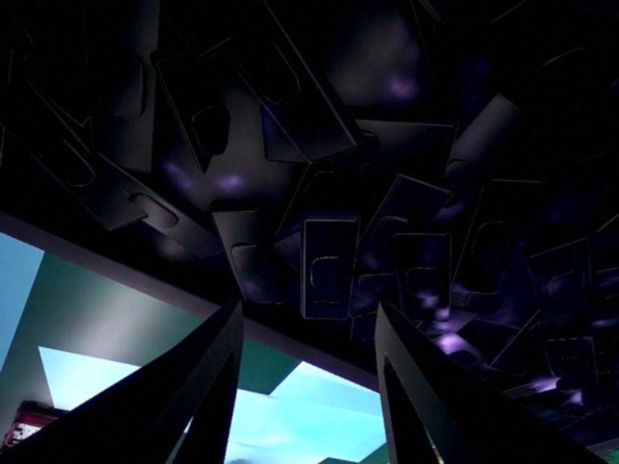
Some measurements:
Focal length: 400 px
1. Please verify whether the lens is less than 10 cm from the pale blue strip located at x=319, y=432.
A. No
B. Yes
A
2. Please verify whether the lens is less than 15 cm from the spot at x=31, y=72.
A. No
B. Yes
B
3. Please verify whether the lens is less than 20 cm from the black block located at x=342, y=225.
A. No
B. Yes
B
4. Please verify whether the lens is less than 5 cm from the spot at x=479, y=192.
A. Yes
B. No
B
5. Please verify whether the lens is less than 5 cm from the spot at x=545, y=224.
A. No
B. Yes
A
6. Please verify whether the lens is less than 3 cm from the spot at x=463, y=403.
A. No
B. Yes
A
